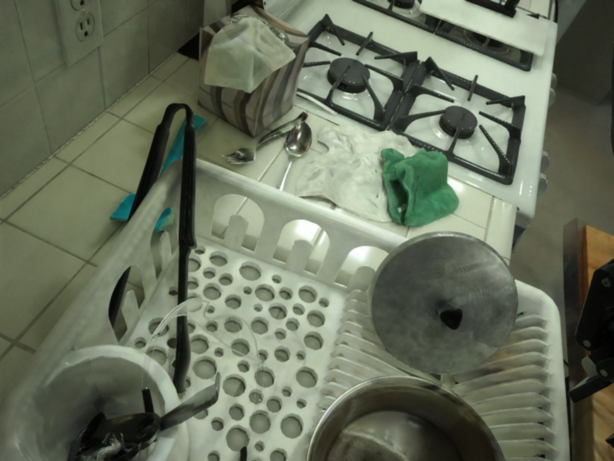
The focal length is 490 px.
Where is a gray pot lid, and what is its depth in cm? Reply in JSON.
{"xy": [450, 277], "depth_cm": 50.0}
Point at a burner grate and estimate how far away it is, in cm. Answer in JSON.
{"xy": [426, 68], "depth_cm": 98.2}
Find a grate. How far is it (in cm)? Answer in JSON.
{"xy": [407, 59], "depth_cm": 97.4}
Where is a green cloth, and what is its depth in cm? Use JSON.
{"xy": [430, 184], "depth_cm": 74.9}
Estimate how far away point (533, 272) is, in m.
1.989
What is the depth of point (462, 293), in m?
0.502
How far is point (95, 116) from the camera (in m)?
0.685
